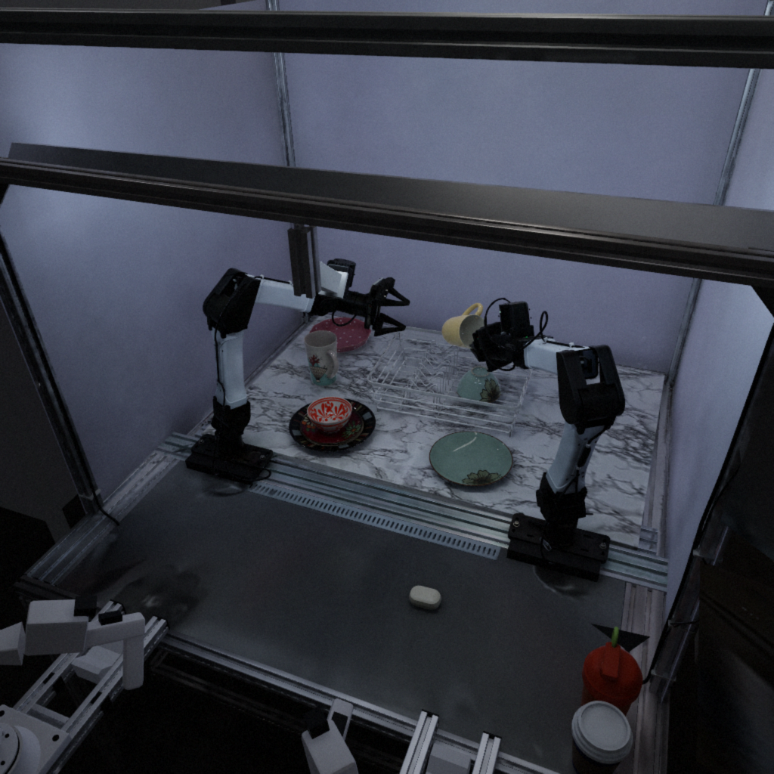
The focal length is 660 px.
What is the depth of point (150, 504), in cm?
151.7
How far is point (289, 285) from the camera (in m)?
1.524
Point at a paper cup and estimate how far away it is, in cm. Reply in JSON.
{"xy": [602, 727], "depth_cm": 94.1}
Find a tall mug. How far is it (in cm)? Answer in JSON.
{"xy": [323, 354], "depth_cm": 182.0}
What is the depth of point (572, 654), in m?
1.177
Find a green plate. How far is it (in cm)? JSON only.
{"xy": [474, 450], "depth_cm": 162.9}
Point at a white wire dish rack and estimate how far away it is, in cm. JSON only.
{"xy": [376, 383], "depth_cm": 168.7}
